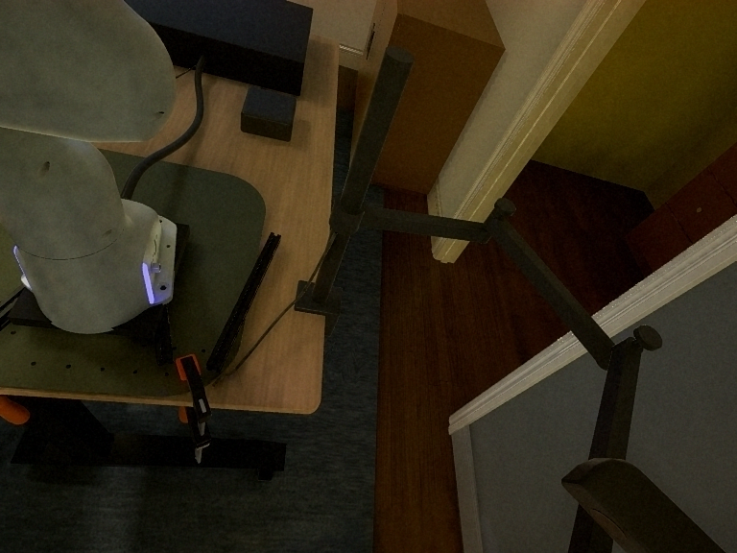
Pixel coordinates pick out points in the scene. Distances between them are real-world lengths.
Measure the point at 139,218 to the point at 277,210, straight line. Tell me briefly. Somewhere around 28.8 centimeters.
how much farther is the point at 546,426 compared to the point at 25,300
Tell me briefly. Close to 45.3 centimeters.
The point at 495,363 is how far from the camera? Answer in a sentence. It's about 166.3 centimeters away.
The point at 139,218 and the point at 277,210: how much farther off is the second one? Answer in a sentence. The point at 277,210 sits 25.0 centimeters further back.
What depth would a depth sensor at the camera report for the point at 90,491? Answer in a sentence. I'd say 104.4 centimeters.
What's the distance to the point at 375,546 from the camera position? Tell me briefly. 115.6 centimeters.
